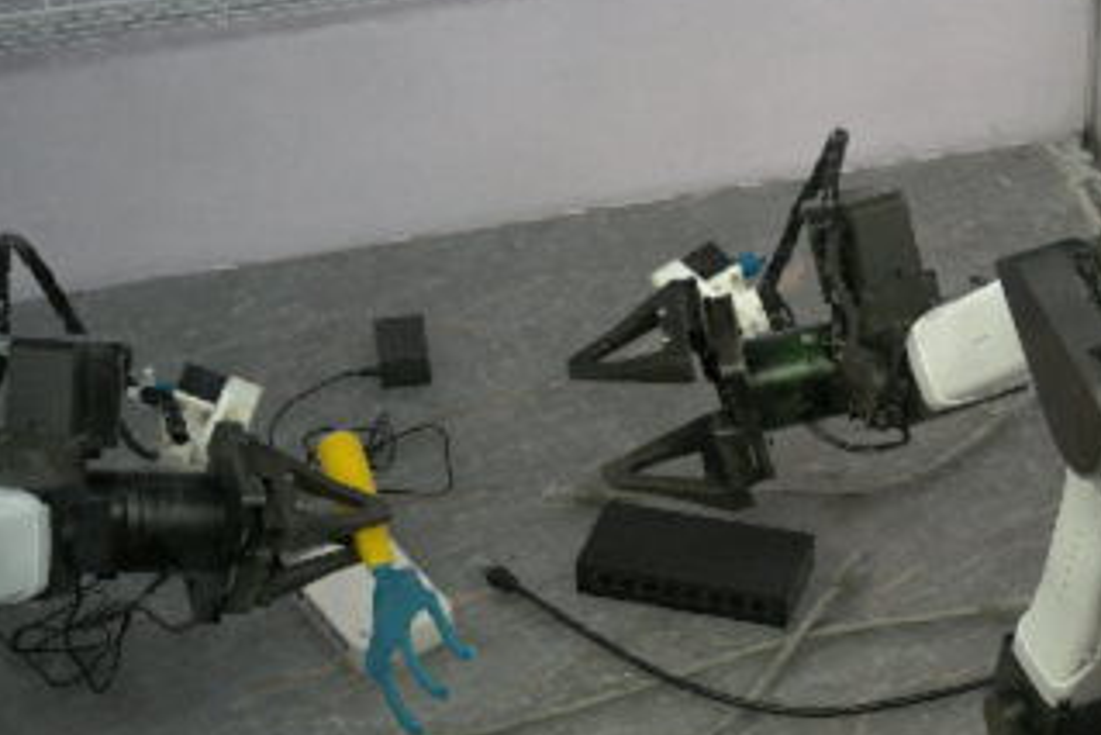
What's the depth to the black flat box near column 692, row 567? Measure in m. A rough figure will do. approx. 2.1 meters
